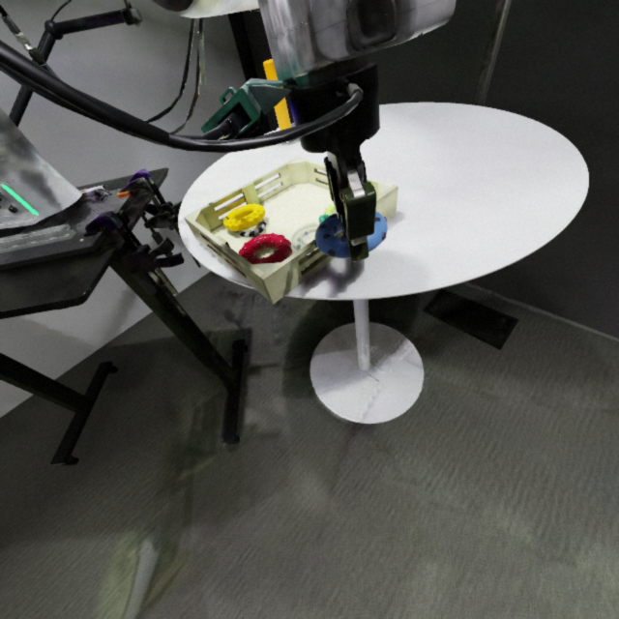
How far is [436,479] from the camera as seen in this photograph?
110.0 centimetres

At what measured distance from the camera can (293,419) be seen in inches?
53.27

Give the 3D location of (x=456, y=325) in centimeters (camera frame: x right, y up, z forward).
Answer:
(82.9, -9.0, 153.6)

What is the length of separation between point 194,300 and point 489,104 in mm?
2014

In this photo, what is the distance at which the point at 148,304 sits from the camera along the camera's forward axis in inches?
35.46

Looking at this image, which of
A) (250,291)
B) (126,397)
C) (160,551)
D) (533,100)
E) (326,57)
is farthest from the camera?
(250,291)

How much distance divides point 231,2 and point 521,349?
66.89 inches

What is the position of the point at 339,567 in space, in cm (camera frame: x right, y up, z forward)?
(11.0, -93.2, 98.2)

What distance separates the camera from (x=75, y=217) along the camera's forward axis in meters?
0.715

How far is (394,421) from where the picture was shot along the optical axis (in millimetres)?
1269

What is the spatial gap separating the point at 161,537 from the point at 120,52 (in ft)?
7.379

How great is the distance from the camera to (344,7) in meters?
0.163

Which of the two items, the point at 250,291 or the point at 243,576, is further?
the point at 250,291

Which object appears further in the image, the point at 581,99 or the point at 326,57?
the point at 581,99

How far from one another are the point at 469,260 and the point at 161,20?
199.2cm

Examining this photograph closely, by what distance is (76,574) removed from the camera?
1098 mm

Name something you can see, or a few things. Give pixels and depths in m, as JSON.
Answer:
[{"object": "yellow ring", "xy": [256, 215], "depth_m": 0.533}]

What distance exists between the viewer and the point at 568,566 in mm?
893
